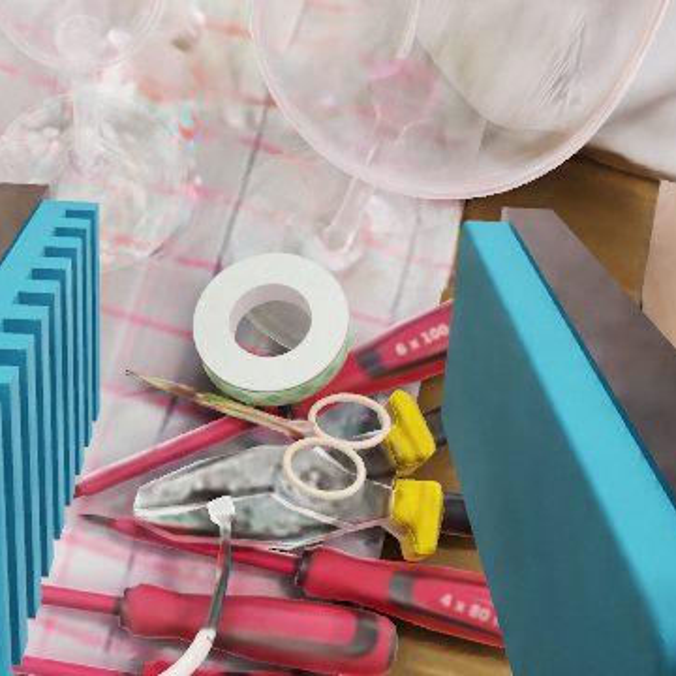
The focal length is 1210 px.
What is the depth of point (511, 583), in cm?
6.4
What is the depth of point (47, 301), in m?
0.067
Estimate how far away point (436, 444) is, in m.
0.387
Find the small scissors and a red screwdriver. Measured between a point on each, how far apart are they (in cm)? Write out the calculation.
Small scissors: pixel (215, 402), depth ≈ 38.6 cm
Red screwdriver: pixel (291, 626), depth ≈ 36.0 cm
Offset across the image ≈ 7.0 cm
Depth offset = 38.6 − 36.0 = 2.6 cm
Distance = √(offset across the image² + depth offset²) = √(7.0² + 2.6²) = 7.5 cm
